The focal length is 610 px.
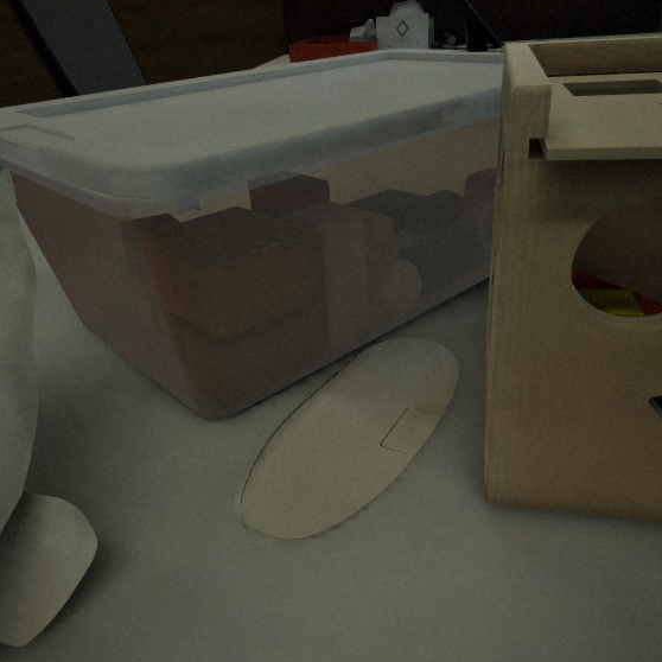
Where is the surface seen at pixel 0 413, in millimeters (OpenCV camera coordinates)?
(-102, 25, 190)

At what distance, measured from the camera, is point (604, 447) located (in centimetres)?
19.7

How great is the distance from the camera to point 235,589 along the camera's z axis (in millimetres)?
197

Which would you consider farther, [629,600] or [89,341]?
[89,341]

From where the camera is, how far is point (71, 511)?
196mm

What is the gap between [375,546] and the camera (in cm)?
20.8

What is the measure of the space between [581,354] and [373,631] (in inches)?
4.08

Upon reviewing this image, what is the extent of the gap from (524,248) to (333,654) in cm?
12.8

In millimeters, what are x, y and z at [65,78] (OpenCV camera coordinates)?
(-546, -519, 1265)

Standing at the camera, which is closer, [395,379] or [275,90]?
[395,379]

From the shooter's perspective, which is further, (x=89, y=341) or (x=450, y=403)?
(x=89, y=341)

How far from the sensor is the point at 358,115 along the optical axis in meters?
0.25

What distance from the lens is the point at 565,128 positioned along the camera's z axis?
0.549 feet

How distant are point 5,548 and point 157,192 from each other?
12.1cm

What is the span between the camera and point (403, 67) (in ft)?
1.42

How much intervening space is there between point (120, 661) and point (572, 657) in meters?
0.13

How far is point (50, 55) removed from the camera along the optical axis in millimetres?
1238

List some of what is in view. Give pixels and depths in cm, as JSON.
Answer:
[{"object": "chair", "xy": [56, 24], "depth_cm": 136.5}, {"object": "lidded plastic bin", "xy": [286, 259], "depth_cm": 25.4}, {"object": "oval card", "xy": [332, 463], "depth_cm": 24.4}]
